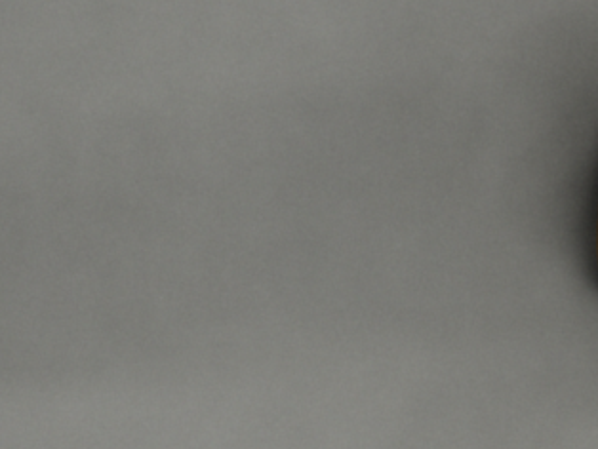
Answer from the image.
<question>the spot at [496, 149] further than 0.2 metres from cam
True or false?</question>
<answer>True</answer>
<question>Depth of the spot at [543, 61] from the viewer? (in meters)</question>
<answer>0.320 metres</answer>
<question>What's the z-distance of the spot at [149, 219] from the camera? (in meters)</question>
<answer>0.296 metres</answer>
<question>Camera-to-spot at [2, 107] range? (in meters)</question>
<answer>0.293 metres</answer>
<question>Please report the distance between the lens and the spot at [141, 25]. (in meters)</question>
<answer>0.303 metres</answer>
<question>In this photo, does the spot at [86, 37] lie less than 0.5 metres from the point the shot was taken from? True or false?</question>
<answer>True</answer>
<question>Estimate, in the real 3D scene, the distance from the spot at [141, 25] to the spot at [496, 149]. (in meters)</question>
<answer>0.138 metres</answer>
